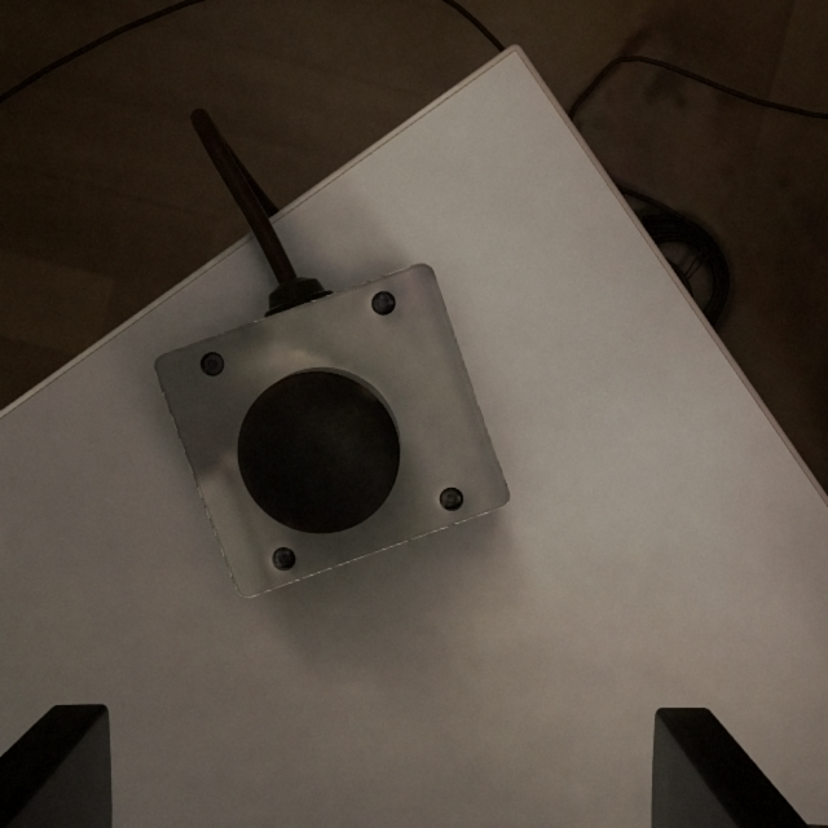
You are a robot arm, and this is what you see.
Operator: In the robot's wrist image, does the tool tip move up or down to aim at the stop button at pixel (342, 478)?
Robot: up
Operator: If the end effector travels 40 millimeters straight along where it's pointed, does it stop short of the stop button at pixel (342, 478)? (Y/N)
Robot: Y.
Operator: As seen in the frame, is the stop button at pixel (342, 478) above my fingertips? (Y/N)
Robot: Y.
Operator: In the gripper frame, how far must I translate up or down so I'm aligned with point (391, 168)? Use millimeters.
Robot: up by 115
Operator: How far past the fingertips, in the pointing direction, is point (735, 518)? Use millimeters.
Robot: 187
